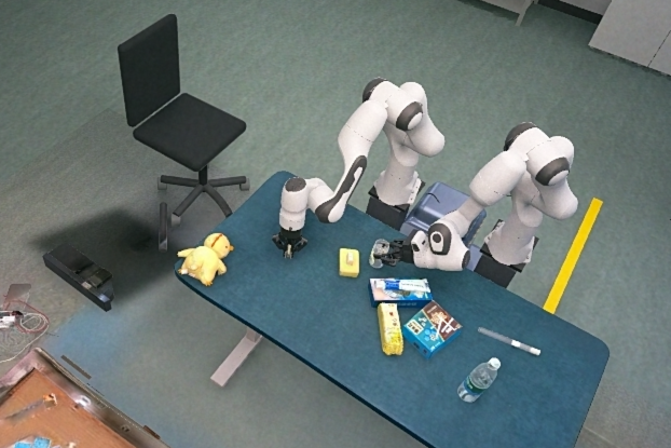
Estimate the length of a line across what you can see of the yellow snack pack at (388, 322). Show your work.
Physical size ≈ 18.2 cm
Endpoints: (386, 303), (393, 354)
Apparent size = √((393 − 386)² + (354 − 303)²) = 51 px
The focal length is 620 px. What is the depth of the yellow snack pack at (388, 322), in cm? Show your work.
Depth = focal length × physical size / apparent size = 620 × 18.2 / 51 = 221.3 cm
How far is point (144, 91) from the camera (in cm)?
309.7
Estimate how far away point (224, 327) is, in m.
2.99
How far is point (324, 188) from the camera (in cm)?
207.6
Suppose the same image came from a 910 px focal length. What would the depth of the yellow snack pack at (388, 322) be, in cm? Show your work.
Depth = focal length × physical size / apparent size = 910 × 18.2 / 51 = 324.7 cm
